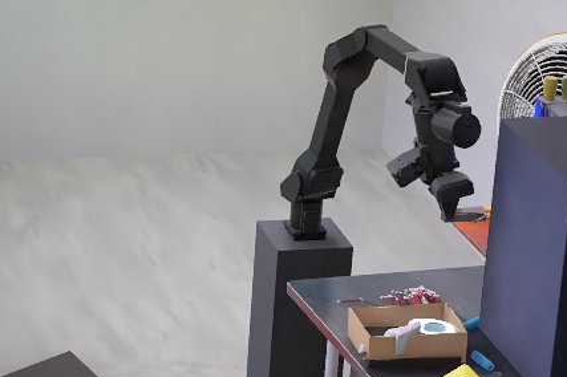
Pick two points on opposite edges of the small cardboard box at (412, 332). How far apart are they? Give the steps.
True size ≈ 20.2 cm
Edge pixels: (347, 332), (467, 332)
Size in the image = 467 − 347 = 120 px
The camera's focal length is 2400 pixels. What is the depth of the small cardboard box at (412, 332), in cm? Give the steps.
Distance from the camera = focal length × true size / size in the image = 2400 × 20.2 / 120 = 404.0 cm
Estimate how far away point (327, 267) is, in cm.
426.9
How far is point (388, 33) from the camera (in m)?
3.996
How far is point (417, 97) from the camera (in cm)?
386.5
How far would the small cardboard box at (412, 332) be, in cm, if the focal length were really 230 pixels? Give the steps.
Distance from the camera = focal length × true size / size in the image = 230 × 20.2 / 120 = 38.7 cm
